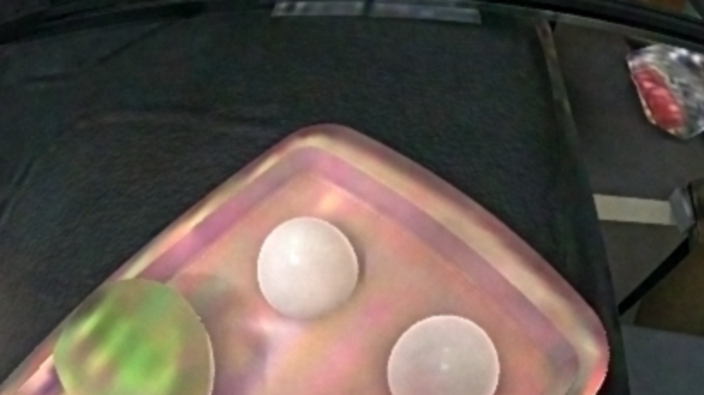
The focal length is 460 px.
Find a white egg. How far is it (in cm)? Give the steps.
Location: (313, 256)
Edge pixels: (257, 267), (357, 267)
Size in the image = 357 − 257 = 100 px
Actual size ≈ 3.3 cm
Distance = focal length × actual size / size in the image = 460 × 3.3 / 100 = 15.2 cm
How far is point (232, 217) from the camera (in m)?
0.171
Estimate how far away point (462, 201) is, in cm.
16.6
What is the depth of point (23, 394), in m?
0.129
